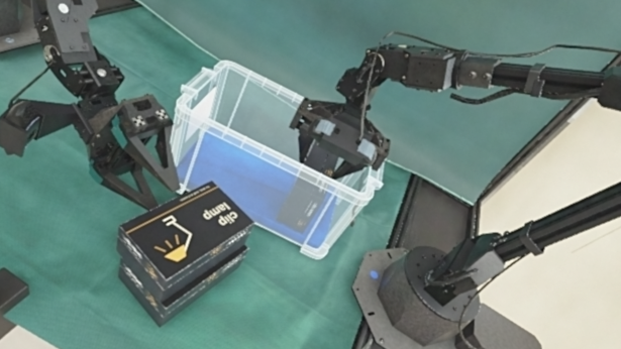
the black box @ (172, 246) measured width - 10 cm.
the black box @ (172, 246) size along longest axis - 15 cm.
